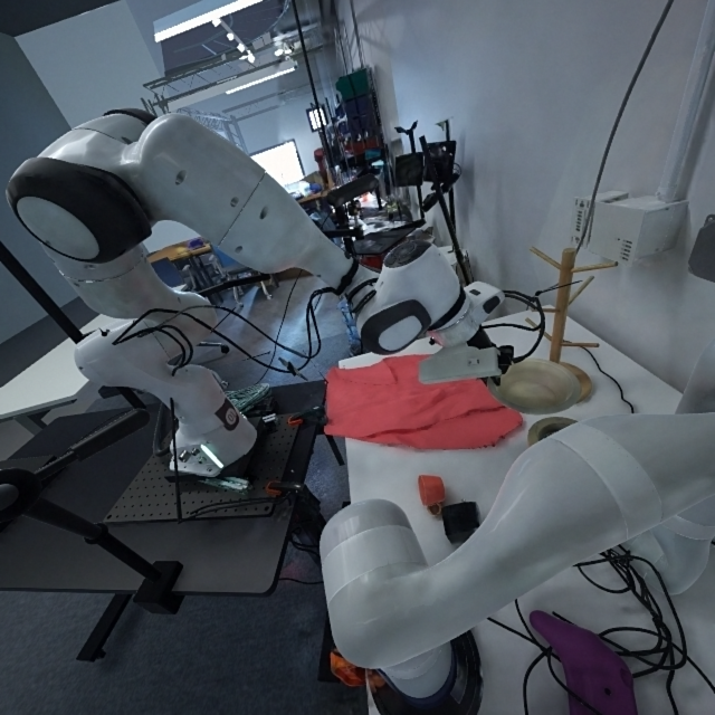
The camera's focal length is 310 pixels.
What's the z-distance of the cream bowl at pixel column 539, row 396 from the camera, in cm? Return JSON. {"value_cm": 62.3}
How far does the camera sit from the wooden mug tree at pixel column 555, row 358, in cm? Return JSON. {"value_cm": 74.4}
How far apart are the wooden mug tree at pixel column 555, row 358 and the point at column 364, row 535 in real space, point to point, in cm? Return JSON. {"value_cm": 68.4}
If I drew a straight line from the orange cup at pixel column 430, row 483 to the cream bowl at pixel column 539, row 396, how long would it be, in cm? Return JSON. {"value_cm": 27.6}
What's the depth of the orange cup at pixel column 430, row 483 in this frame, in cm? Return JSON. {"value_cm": 60.9}
